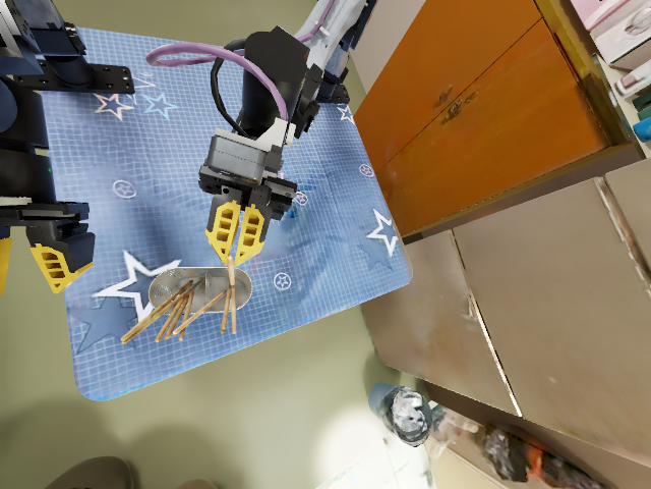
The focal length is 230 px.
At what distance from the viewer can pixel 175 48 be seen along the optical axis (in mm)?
177

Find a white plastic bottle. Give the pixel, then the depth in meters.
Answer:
(622, 87), 0.568 meters

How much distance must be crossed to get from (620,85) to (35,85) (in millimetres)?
1341

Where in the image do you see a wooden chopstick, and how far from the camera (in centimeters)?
(137, 326), 29.4 centimeters

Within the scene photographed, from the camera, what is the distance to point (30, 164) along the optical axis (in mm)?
216

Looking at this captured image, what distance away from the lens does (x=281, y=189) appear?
0.25m

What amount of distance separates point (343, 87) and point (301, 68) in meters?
0.71

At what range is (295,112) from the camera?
0.980 feet

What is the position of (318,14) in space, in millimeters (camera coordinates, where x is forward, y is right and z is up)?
(319, -9, 317)

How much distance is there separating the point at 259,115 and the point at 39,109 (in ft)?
0.68

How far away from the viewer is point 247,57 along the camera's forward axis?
199 millimetres

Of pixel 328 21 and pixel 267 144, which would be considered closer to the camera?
pixel 267 144

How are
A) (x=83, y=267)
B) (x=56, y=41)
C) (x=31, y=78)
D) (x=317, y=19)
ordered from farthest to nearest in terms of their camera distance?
(x=31, y=78)
(x=56, y=41)
(x=317, y=19)
(x=83, y=267)

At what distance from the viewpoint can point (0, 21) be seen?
0.635 feet

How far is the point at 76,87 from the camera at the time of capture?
1.665 ft

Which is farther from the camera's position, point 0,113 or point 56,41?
point 56,41

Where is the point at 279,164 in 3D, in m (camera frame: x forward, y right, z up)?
(0.188, -0.038, 0.065)

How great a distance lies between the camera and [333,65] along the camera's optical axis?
0.59m

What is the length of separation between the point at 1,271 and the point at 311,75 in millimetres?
411
